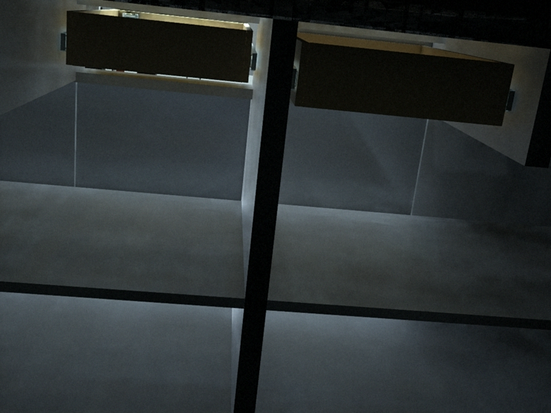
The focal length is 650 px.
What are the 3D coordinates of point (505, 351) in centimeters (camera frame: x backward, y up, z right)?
(-152.8, -34.3, 54.2)

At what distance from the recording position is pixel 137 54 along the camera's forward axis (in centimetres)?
123.5

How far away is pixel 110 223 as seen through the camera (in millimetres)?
1300

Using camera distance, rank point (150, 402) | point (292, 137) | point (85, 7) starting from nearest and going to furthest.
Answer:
point (150, 402)
point (85, 7)
point (292, 137)

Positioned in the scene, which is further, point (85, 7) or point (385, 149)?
point (385, 149)

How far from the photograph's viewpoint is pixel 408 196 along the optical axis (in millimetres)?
1605

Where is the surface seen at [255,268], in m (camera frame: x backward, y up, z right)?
(-1.016, -0.097, -0.031)

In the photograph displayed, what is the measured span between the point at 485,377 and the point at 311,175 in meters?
0.602

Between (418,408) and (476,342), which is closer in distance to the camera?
(418,408)

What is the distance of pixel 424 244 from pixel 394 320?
0.319m

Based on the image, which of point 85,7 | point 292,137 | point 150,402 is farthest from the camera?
point 292,137

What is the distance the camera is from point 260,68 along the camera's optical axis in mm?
1171

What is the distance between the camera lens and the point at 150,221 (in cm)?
133.8

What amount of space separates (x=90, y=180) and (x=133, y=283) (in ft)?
1.891

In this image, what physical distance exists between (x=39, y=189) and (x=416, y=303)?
0.885 m

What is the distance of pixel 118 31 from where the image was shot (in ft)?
4.006

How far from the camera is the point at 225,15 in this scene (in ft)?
4.481

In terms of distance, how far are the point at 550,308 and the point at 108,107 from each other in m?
1.024

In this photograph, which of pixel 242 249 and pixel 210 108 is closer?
pixel 242 249

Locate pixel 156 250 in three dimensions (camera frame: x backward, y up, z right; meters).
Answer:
(-1.190, -0.081, -0.219)

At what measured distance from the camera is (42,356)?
1.300 metres

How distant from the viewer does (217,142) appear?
1.537 m

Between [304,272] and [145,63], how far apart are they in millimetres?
501
